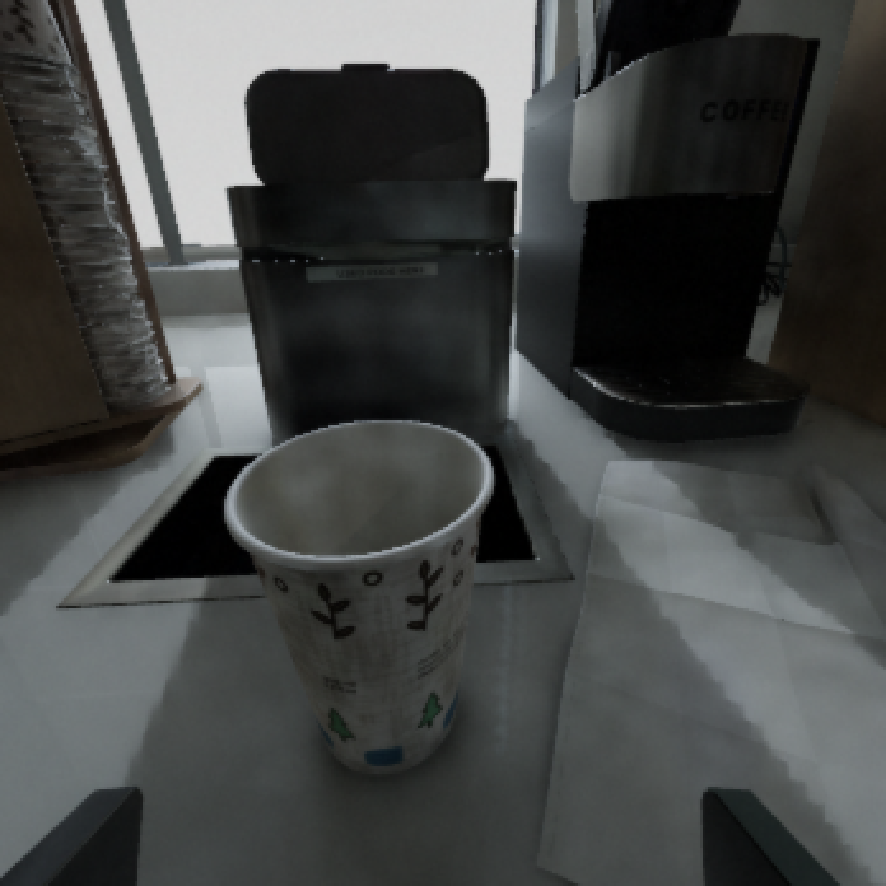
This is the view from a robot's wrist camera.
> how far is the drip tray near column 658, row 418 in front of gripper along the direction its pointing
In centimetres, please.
29.7 centimetres
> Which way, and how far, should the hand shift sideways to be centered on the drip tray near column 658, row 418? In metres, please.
Right: 0.192 metres
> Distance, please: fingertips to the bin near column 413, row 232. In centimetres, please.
35.4 centimetres
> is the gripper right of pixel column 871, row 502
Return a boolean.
False
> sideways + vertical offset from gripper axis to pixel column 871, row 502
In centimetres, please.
Right: 30.5 centimetres / up: 3.0 centimetres
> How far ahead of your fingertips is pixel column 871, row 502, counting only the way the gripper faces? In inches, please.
9.1 inches
